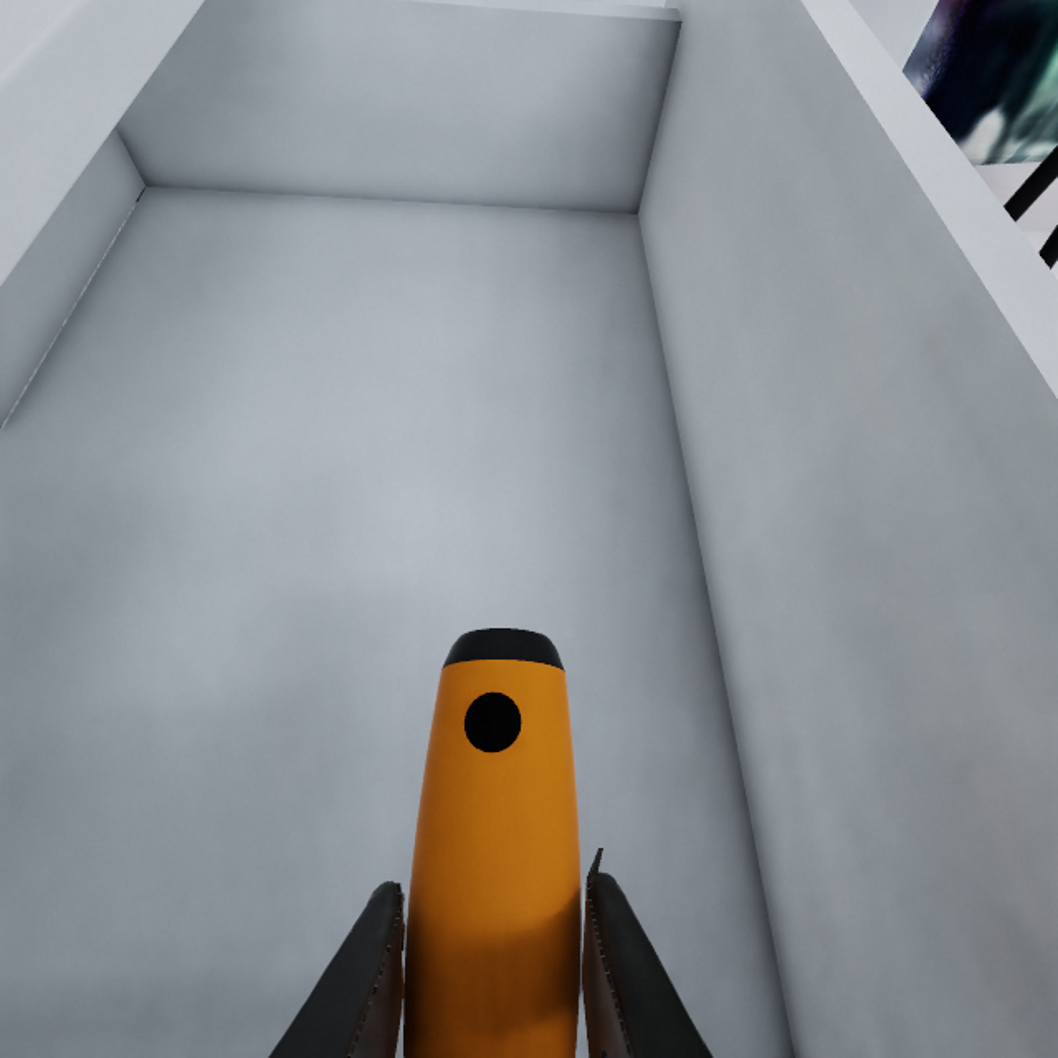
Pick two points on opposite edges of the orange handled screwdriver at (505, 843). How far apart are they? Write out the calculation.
True size ≈ 2.5 cm
Edge pixels: (415, 843), (580, 843)
Apparent size = 580 - 415 = 165 px
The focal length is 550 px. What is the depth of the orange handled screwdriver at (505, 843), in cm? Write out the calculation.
Depth = focal length * true size / apparent size = 550 * 2.5 / 165 = 8.3 cm
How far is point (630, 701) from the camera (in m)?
0.19
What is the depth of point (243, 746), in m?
0.18
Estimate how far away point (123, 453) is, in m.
0.23
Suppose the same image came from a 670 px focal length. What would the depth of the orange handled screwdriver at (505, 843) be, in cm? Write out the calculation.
Depth = focal length * true size / apparent size = 670 * 2.5 / 165 = 10.2 cm
